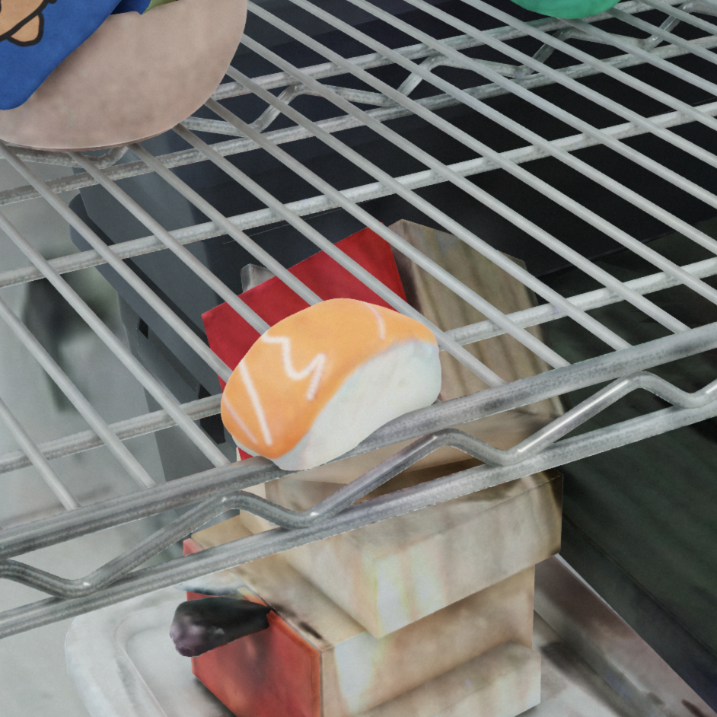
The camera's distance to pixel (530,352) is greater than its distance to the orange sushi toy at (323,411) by 516 millimetres.
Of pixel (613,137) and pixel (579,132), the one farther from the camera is pixel (579,132).
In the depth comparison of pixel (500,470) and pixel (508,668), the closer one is pixel (500,470).
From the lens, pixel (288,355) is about 493 millimetres away.
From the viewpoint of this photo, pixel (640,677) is 1090 millimetres away.
